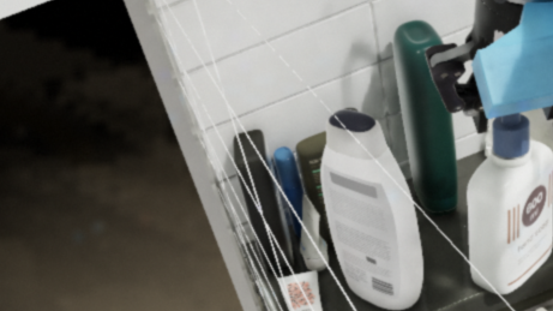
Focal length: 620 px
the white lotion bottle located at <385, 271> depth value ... 63 cm
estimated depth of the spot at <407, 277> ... 63 cm
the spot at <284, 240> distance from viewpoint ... 72 cm
